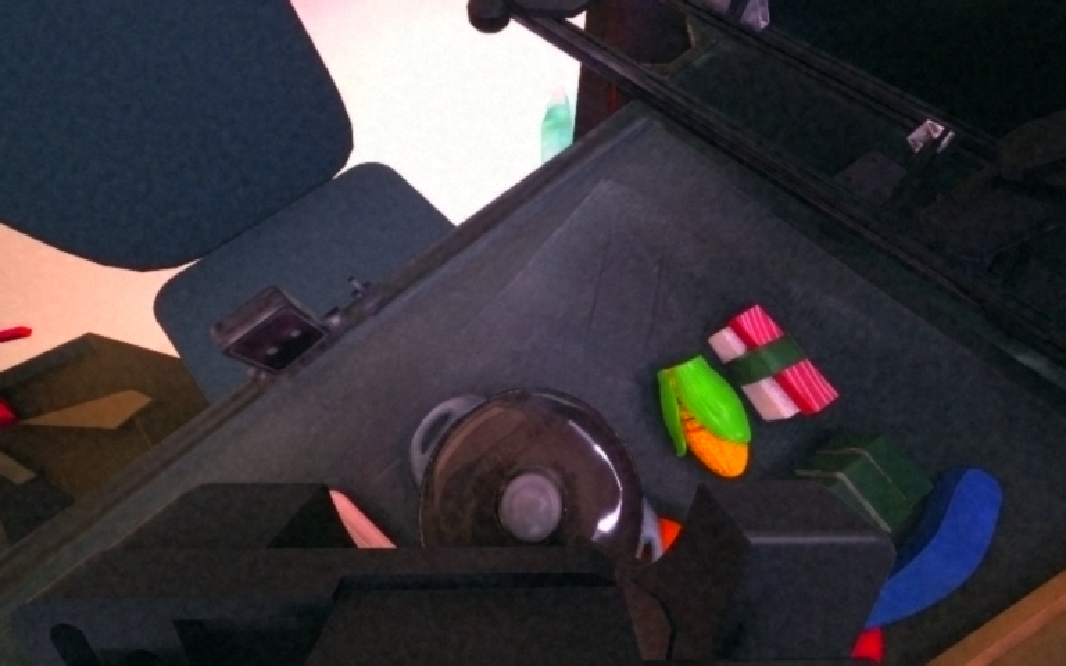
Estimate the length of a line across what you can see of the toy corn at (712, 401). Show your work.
Physical span: about 3.0 cm
Opposite edges: (696, 418), (729, 386)
Apparent span = sqrt((729 - 696)^2 + (418 - 386)^2) = 46 px
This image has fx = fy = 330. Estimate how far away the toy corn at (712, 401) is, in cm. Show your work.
Distance from the camera = focal length * physical span / apparent span = 330 * 3.0 / 46 = 21.5 cm
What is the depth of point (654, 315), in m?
0.270
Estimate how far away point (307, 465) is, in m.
0.226
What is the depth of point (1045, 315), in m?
0.257
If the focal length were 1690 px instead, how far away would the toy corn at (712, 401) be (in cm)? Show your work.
Distance from the camera = focal length * physical span / apparent span = 1690 * 3.0 / 46 = 110.2 cm
